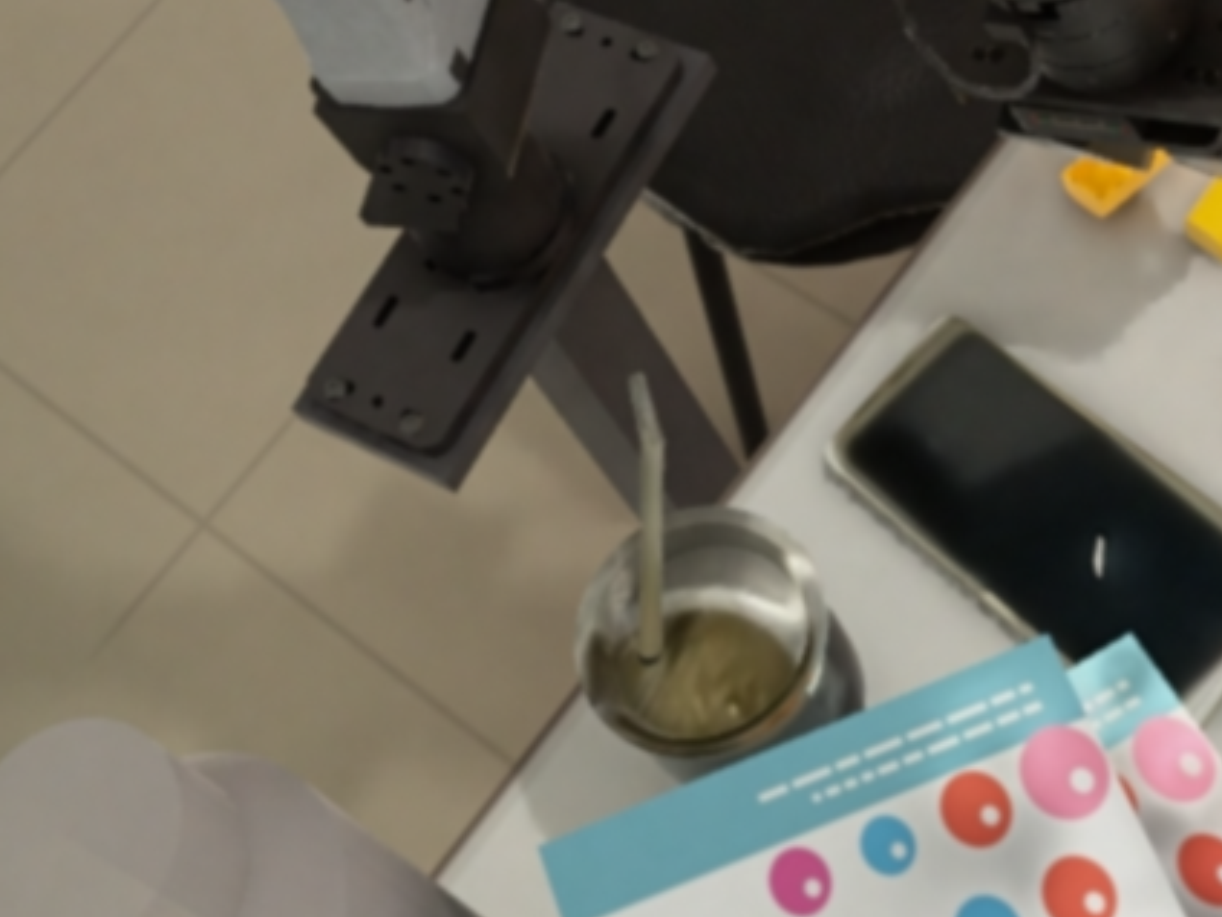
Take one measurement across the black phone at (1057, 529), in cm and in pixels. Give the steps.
Actual size ≈ 8.1 cm
Opposite edges: (996, 613), (1126, 436)
Apparent size = sqrt((1126 - 996)^2 + (613 - 436)^2) = 220 px
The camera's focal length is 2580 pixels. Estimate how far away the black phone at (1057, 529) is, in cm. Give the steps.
Distance from the camera = focal length * actual size / apparent size = 2580 * 8.1 / 220 = 95.0 cm
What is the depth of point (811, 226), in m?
1.283
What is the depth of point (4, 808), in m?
0.636
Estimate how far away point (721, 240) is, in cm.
129.9
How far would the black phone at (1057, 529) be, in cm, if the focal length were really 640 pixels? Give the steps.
Distance from the camera = focal length * actual size / apparent size = 640 * 8.1 / 220 = 23.6 cm
